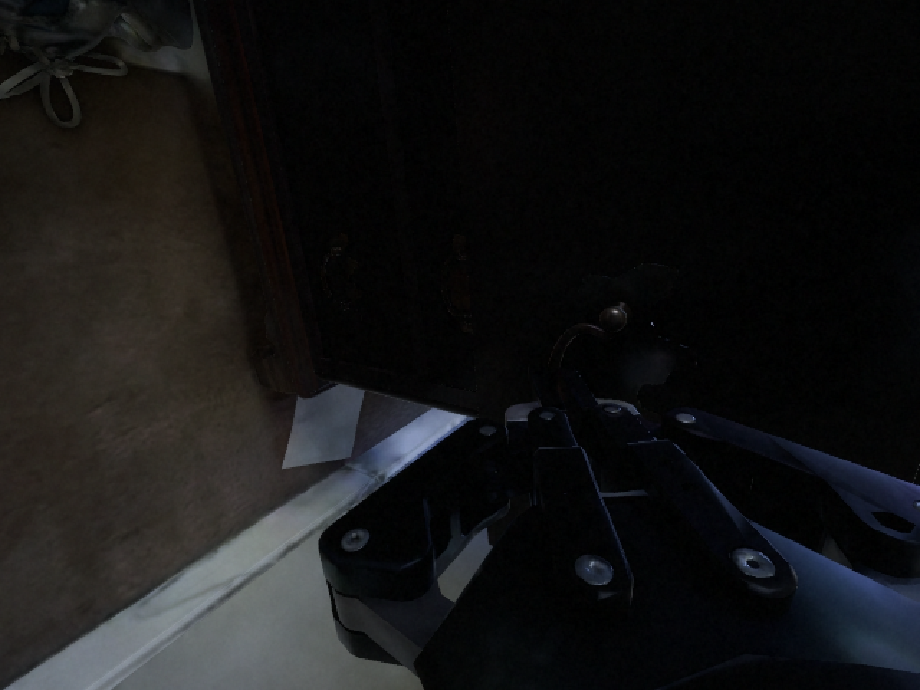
How much more forward travel do the fingers need to be level with the dresser drawer at column 348, row 148 (centimetres)? Just the number. 30.4
The dresser drawer at column 348, row 148 sits on which side of the fingers, left or right? left
